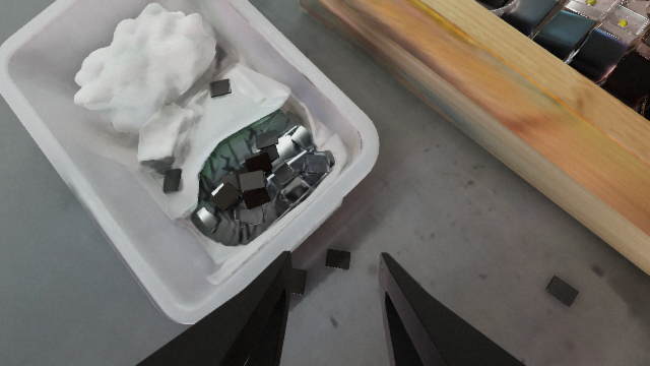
real distance the crumpled white sheet at pixel (147,99) to point (286,95): 11.5 cm
nearest to cam (point (196,365)|point (294,170)): Point (196,365)
point-to-point distance point (205,225)–point (294,170): 8.2 cm
direct distance point (196,365)–point (127,186): 18.2 cm
depth of the crumpled white sheet at pixel (147,99): 20.2 cm
measured depth of point (205,225): 19.9 cm
